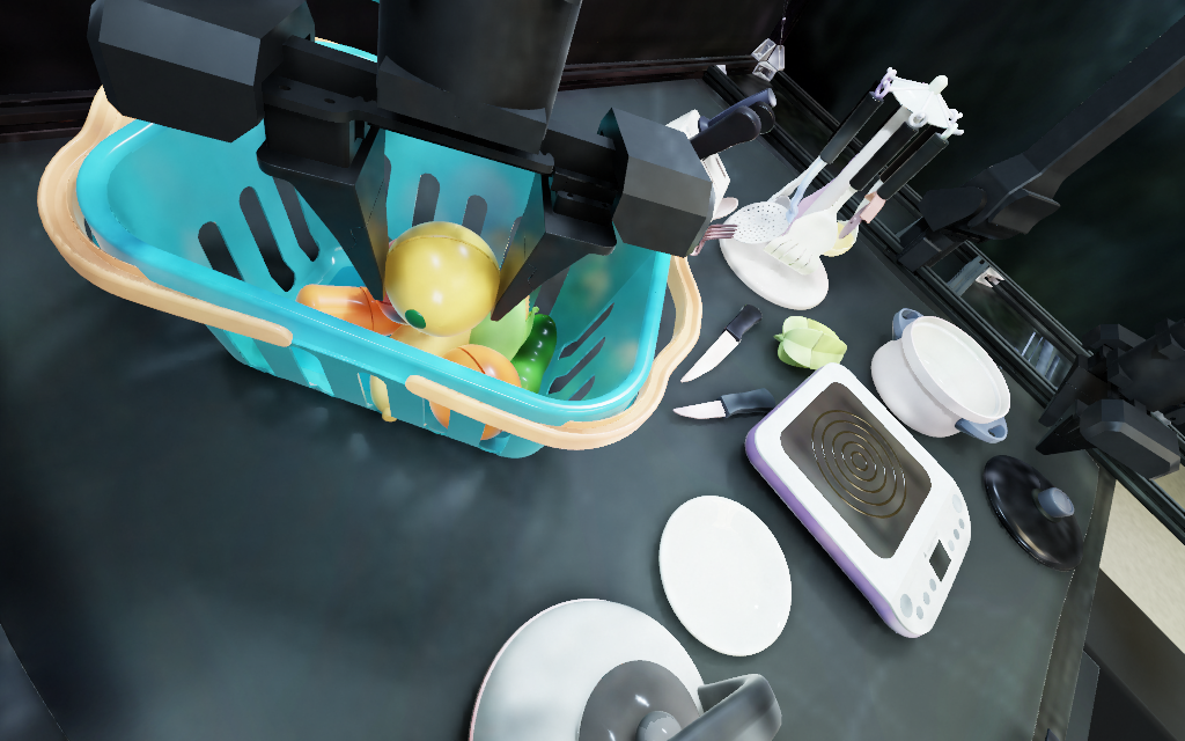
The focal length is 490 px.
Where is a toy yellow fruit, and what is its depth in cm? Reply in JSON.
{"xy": [434, 284], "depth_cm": 20.1}
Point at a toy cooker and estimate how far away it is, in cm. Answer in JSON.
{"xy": [843, 434], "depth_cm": 39.6}
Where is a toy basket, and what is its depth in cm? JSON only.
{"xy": [178, 176], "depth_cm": 21.9}
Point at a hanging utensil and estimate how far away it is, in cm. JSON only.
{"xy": [912, 164], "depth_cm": 41.0}
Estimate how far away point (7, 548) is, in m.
0.22
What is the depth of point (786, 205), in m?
0.54
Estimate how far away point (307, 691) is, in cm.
22.8
